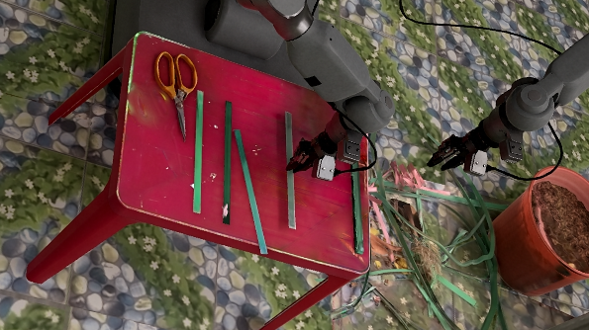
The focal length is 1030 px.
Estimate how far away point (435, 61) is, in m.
3.542
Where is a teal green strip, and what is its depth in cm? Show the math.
Pixel: (253, 204)
Edges: (236, 129), (264, 253)
Size in pixels = sqrt((264 - 236)^2 + (253 - 129)^2) = 127 px
True size: about 29.0 cm
Distance = focal length * true size / size in pixels = 1030 * 29.0 / 127 = 235.2 cm
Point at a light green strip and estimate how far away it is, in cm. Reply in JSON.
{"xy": [197, 147], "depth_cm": 225.3}
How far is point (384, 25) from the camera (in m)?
3.500
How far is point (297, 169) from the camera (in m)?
2.312
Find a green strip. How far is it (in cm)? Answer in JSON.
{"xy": [229, 106], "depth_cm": 234.5}
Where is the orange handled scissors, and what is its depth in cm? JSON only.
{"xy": [183, 91], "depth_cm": 229.3}
